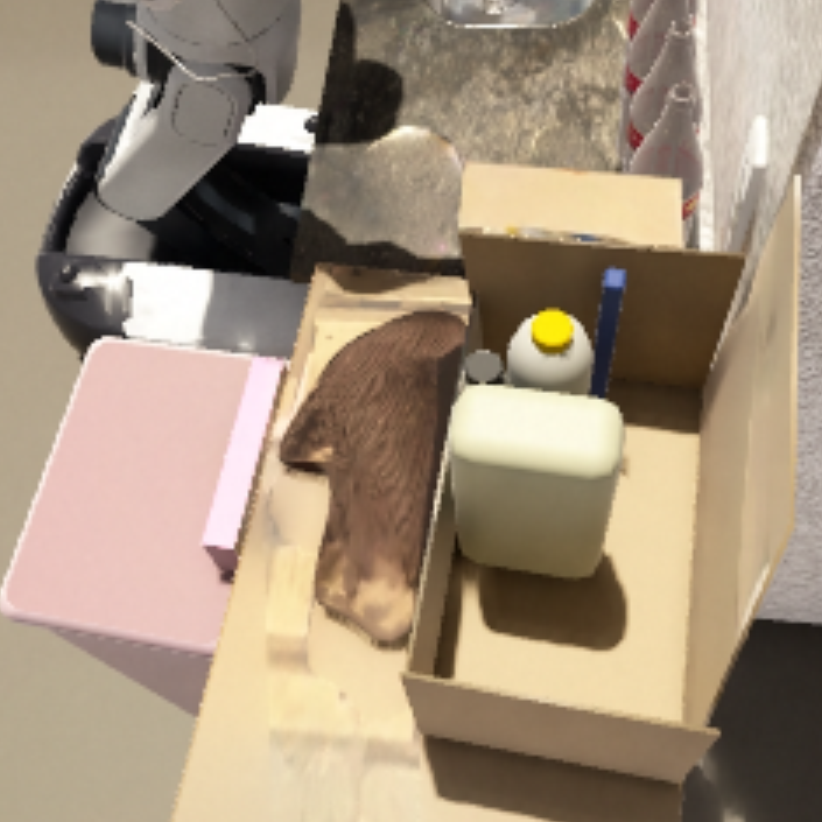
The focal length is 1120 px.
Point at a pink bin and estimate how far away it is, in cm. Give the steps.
Position in the image: (159, 543)
Endpoints: (98, 659), (180, 346)
Apparent span = sqrt((180 - 98)**2 + (659 - 346)**2) = 324 px
True span ~ 42.7 cm
Depth = focal length * true span / apparent span = 1120 * 42.7 / 324 = 147.6 cm
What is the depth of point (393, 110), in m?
1.622
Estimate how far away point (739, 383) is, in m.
1.066
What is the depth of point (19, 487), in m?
2.368
